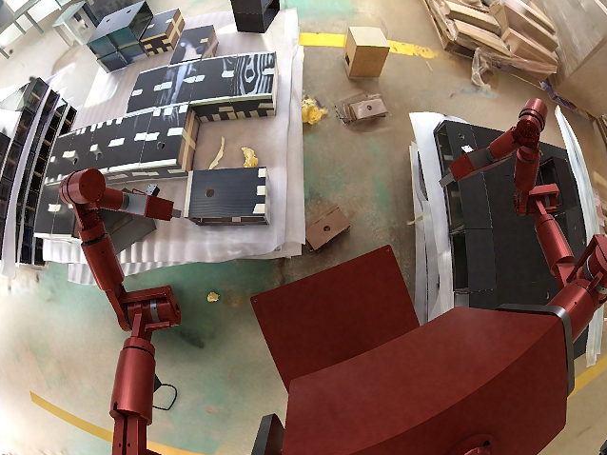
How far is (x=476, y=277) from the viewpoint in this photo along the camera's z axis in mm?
759

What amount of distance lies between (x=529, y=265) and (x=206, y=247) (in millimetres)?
1174

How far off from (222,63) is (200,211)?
0.527 m

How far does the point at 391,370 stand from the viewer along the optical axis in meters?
0.274

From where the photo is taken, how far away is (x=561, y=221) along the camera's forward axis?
0.794m

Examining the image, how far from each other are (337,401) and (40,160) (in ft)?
6.402

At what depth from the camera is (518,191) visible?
0.516 m

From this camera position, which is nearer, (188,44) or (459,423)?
(459,423)

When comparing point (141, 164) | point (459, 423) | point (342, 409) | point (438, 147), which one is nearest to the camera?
point (459, 423)

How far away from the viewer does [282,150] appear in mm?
802

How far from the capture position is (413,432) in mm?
152

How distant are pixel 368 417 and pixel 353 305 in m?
0.749

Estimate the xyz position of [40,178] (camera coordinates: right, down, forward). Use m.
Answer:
(-1.617, -0.301, 1.029)

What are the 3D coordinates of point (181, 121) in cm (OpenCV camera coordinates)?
(-37.4, -32.4, 70.5)

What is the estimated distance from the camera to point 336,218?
1.185 meters

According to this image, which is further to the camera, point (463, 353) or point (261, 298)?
point (261, 298)

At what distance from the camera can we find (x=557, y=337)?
163 millimetres
